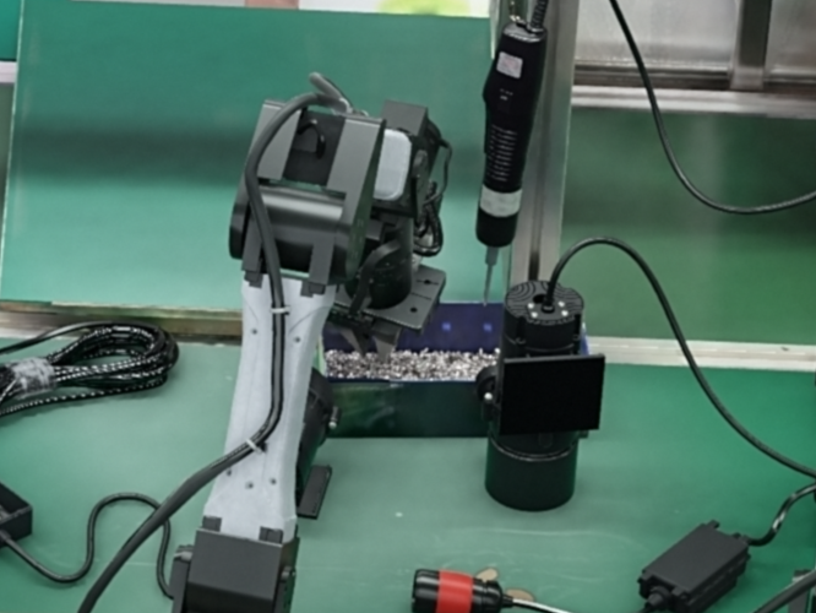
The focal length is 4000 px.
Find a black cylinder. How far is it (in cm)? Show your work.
Pixel: (553, 476)
Endpoints: (485, 467), (575, 476)
Size in the image = sqrt((575 - 485)^2 + (476 - 467)^2) = 90 px
Actual size: about 7.4 cm
Depth = focal length * actual size / size in the image = 4000 * 7.4 / 90 = 328.9 cm
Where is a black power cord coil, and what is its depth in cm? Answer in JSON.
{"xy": [129, 373], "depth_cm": 337.1}
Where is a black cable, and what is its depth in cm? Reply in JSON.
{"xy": [102, 504], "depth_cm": 323.7}
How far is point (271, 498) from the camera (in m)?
2.942
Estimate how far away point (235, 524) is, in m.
2.947
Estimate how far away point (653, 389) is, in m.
3.417
